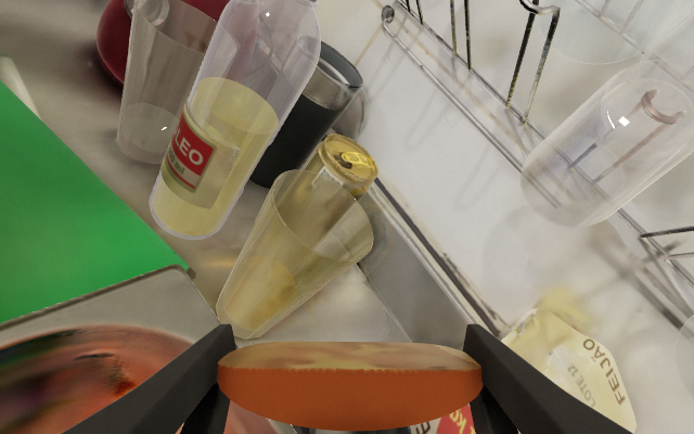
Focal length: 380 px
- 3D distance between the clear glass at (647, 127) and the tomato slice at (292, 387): 18 centimetres.
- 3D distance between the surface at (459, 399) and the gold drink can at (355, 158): 26 centimetres.
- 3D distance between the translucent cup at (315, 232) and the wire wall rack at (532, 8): 22 centimetres.
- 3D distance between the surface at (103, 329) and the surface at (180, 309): 4 centimetres.
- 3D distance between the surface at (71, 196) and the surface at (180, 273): 15 centimetres.
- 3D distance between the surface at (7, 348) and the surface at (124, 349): 5 centimetres.
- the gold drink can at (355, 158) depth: 33 centimetres.
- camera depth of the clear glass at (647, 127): 17 centimetres.
